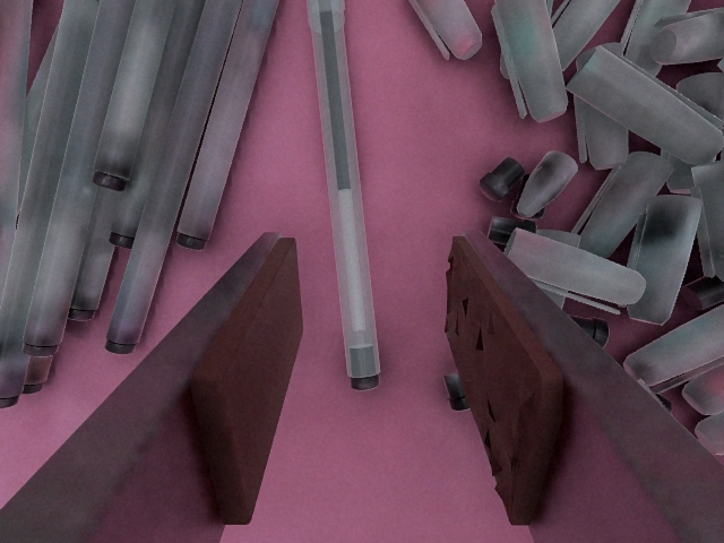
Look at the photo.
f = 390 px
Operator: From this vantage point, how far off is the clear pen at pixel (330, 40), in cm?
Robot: 11.2
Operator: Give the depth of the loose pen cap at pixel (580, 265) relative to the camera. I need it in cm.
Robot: 9.1
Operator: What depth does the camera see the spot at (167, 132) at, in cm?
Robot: 12.0
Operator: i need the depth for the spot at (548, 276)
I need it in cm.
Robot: 9.4
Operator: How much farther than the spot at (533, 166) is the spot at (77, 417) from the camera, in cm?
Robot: 2.2
